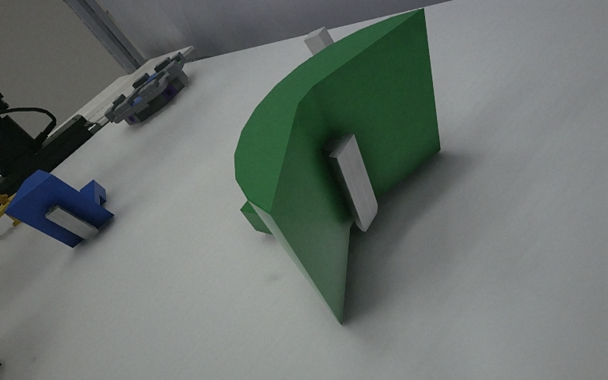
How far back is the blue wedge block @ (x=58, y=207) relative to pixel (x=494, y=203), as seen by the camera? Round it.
15cm
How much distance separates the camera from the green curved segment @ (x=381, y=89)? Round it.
13cm
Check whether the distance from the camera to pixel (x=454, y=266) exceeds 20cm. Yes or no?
No
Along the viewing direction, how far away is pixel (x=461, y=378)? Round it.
10cm
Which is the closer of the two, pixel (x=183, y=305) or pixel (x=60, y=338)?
Pixel (x=183, y=305)
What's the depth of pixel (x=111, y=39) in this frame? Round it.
88cm
